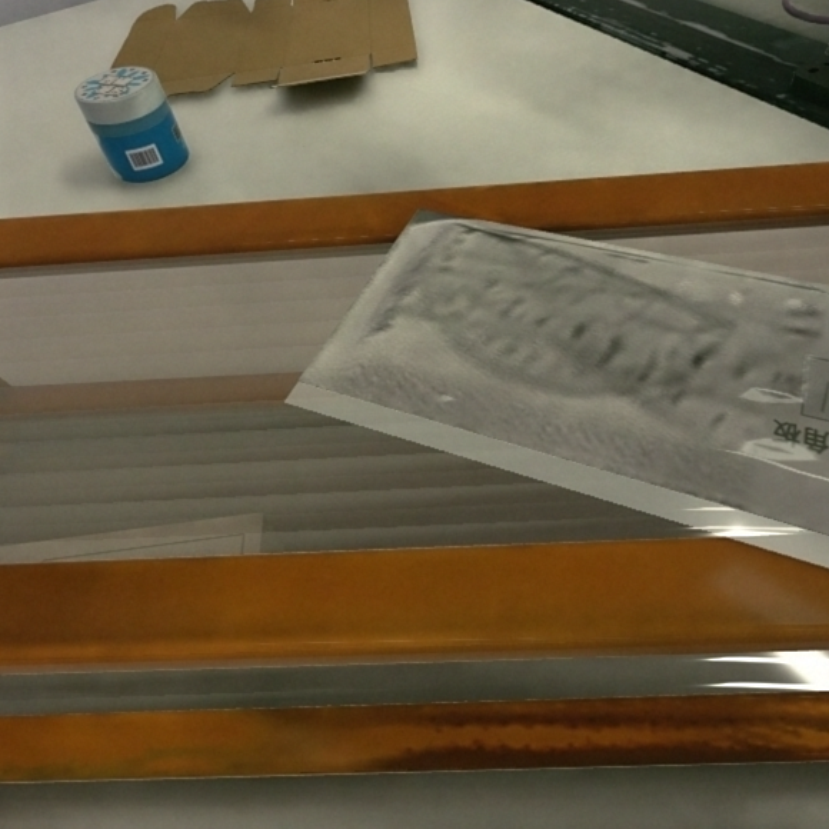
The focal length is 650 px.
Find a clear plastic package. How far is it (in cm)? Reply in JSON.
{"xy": [598, 385], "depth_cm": 15.5}
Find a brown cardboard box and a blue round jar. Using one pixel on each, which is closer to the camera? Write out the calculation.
Brown cardboard box: pixel (380, 30), depth ≈ 71.0 cm
Blue round jar: pixel (160, 153), depth ≈ 53.4 cm
Comparison: 53.4 < 71.0
Closer: blue round jar
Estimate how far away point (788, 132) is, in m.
0.52
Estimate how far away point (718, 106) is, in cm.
55.7
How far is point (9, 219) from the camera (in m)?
0.22
